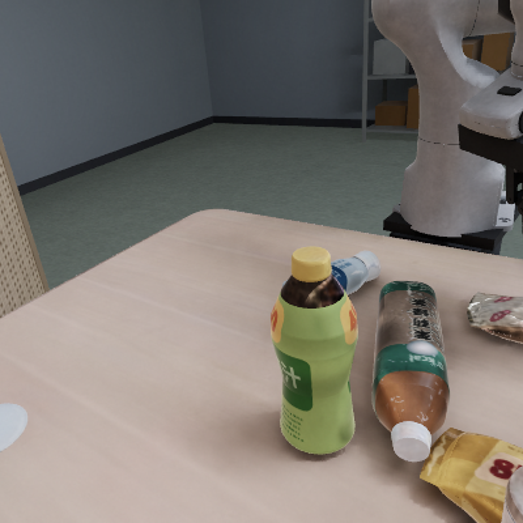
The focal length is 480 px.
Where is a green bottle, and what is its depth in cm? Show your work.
Location: (323, 404)
Edges: (278, 363), (351, 363)
Size in pixels = 351 - 278 = 73 px
Actual size ≈ 5.8 cm
Distance = focal length * actual size / size in pixels = 480 * 5.8 / 73 = 38.1 cm
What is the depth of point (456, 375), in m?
0.495
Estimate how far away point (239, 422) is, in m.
0.472
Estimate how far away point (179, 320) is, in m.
0.643
